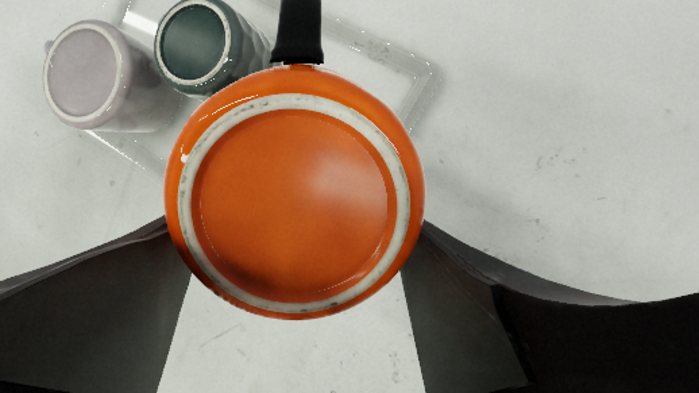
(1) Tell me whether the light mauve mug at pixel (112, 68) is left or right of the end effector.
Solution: Left.
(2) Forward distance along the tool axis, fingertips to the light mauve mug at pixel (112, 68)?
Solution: 7.7 inches.
